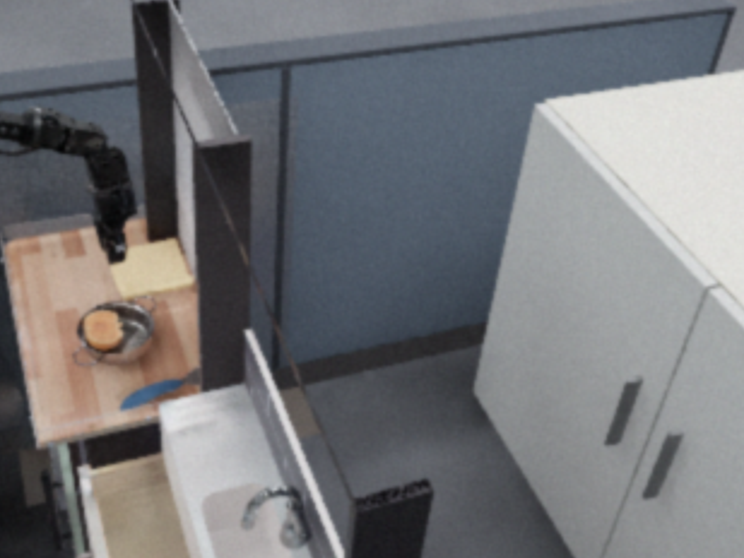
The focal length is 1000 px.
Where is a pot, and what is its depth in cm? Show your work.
Location: (121, 352)
Opposite edges: (77, 330), (154, 330)
Size in pixels = 154 − 77 = 77 px
Real size ≈ 10.0 cm
Depth = focal length × real size / size in pixels = 1000 × 10.0 / 77 = 129.9 cm
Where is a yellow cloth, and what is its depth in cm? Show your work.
Location: (160, 258)
Opposite edges: (113, 277), (185, 262)
Size in pixels = √((185 − 113)² + (277 − 262)²) = 74 px
Real size ≈ 10.5 cm
Depth = focal length × real size / size in pixels = 1000 × 10.5 / 74 = 141.9 cm
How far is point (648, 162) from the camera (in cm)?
144.3
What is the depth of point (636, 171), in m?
1.421
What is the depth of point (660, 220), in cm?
133.5
